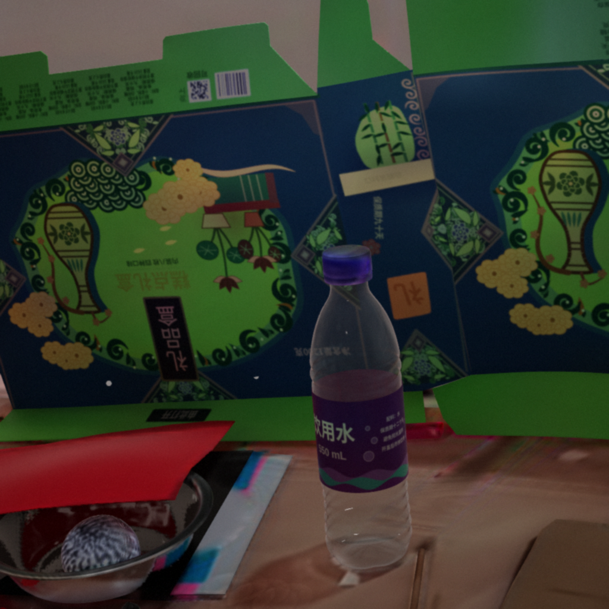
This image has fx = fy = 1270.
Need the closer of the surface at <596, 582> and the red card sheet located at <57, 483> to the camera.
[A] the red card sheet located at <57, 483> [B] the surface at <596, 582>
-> B
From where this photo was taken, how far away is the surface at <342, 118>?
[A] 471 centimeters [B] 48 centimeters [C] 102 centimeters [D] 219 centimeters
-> C
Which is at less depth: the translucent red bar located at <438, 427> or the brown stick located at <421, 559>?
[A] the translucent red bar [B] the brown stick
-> B
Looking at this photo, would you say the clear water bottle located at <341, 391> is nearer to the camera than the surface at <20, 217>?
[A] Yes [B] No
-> A
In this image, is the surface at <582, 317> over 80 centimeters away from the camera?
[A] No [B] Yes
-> B
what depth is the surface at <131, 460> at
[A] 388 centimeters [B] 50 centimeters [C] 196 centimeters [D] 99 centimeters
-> D
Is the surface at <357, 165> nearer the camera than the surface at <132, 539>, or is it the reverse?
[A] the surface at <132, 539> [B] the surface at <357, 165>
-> A
